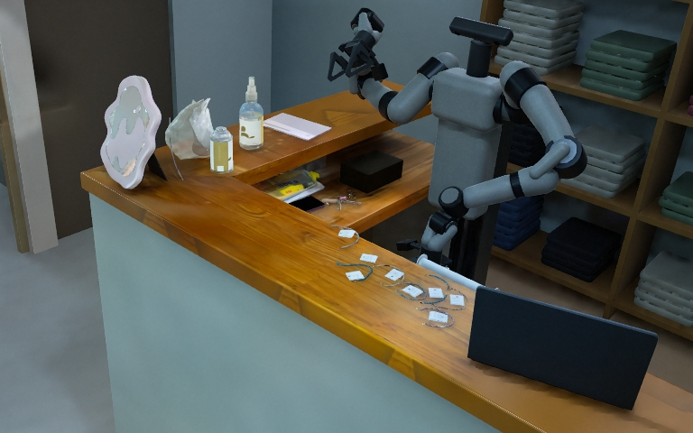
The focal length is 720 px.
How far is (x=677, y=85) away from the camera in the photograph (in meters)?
2.842

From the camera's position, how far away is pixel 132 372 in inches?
87.88

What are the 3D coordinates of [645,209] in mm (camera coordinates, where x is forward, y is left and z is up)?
(3118, -1288, 29)

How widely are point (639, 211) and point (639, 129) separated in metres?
0.479

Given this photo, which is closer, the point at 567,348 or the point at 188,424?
the point at 567,348

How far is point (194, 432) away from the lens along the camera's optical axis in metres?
2.090

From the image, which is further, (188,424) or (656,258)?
(656,258)

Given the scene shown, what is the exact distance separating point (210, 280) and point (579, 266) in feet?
7.090

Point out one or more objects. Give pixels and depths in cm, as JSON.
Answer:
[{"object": "black laptop", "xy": [615, 350], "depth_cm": 121.0}, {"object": "table mirror", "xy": [128, 127], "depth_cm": 191.0}, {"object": "translucent whitish ornament", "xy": [198, 130], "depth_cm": 203.4}, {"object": "black box", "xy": [365, 168], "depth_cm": 247.3}, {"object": "clear spray bottle", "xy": [248, 135], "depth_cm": 219.1}]

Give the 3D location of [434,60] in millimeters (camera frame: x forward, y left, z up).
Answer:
(2055, -250, 442)

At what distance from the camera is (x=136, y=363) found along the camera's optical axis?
2.191 metres

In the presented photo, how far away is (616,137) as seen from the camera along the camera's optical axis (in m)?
3.285

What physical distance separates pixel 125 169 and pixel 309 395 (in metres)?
0.769

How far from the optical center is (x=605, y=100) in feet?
9.900

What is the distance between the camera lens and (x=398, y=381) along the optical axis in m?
1.446

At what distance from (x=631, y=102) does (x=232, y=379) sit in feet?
6.672

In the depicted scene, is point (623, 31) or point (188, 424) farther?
point (623, 31)

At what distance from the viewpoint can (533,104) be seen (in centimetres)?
174.1
